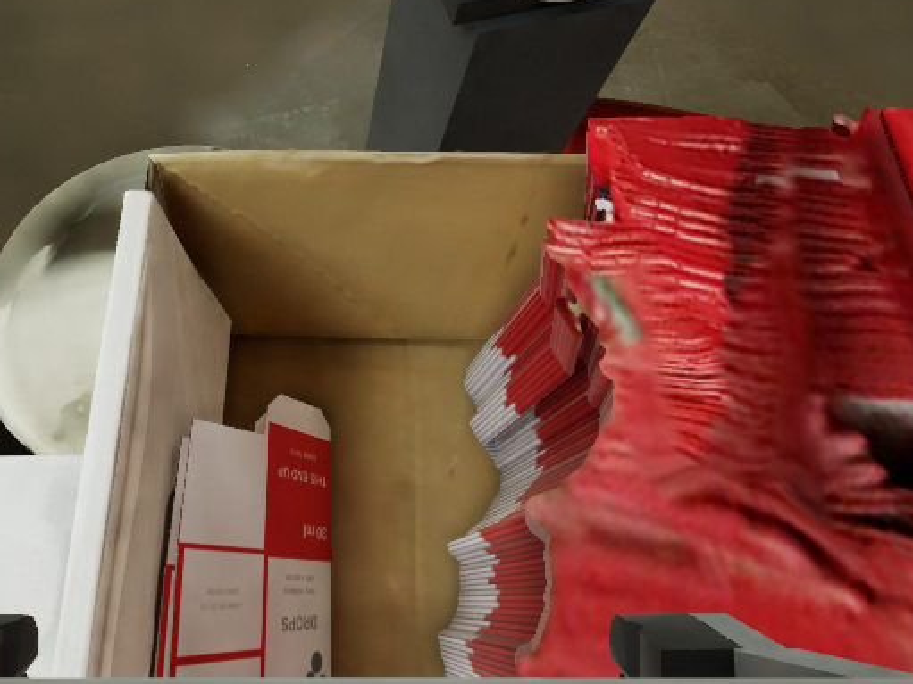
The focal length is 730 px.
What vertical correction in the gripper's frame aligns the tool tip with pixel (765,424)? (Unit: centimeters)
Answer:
2.9 cm up
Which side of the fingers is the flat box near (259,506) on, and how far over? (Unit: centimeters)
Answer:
3.8 cm left
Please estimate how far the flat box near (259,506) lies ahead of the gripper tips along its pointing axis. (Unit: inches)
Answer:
8.8 in
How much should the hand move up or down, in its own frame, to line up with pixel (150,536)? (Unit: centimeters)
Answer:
1.3 cm down
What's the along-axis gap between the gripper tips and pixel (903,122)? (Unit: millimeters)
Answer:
160 mm
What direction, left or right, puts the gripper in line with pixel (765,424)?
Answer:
right
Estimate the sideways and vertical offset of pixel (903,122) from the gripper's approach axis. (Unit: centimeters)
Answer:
20.9 cm right and 13.9 cm up
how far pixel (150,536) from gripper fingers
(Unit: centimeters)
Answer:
17.8 cm
